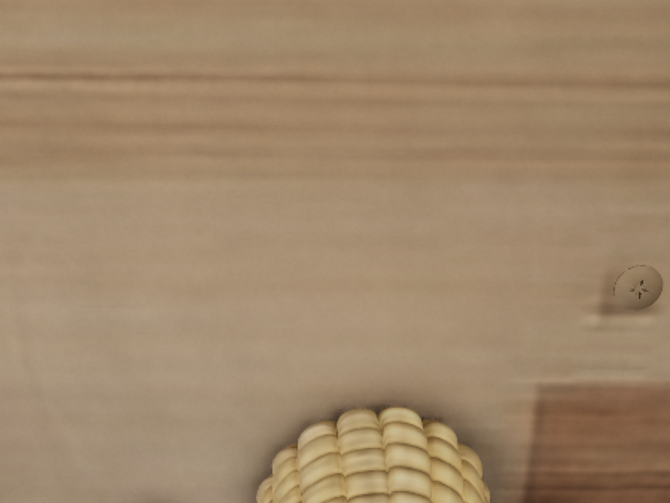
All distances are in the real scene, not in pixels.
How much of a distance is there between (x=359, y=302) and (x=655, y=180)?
0.145 feet

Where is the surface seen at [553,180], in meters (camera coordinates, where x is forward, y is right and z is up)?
(0.104, 0.030, 0.010)

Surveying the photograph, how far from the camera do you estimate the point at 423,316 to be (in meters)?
0.111

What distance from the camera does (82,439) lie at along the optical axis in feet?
0.392

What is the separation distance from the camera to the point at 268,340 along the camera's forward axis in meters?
0.113

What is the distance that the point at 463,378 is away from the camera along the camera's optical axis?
11.5 cm

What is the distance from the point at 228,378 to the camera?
0.115 meters

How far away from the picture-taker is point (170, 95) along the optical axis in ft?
0.330

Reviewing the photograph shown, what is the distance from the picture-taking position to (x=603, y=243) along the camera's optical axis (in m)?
0.107

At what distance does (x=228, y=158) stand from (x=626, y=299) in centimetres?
6.0

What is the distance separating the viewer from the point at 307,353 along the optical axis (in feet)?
0.373

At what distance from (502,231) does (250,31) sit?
43 mm

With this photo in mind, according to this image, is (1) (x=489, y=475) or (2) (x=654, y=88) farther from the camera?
(1) (x=489, y=475)

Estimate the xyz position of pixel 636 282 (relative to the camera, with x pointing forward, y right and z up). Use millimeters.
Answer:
(109, 43, -4)

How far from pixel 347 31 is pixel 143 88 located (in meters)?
0.027

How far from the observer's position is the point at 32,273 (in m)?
0.109

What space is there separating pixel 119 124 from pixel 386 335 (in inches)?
1.87

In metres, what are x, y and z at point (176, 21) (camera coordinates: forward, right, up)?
(0.097, -0.020, 0.029)

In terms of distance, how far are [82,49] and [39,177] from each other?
19 millimetres
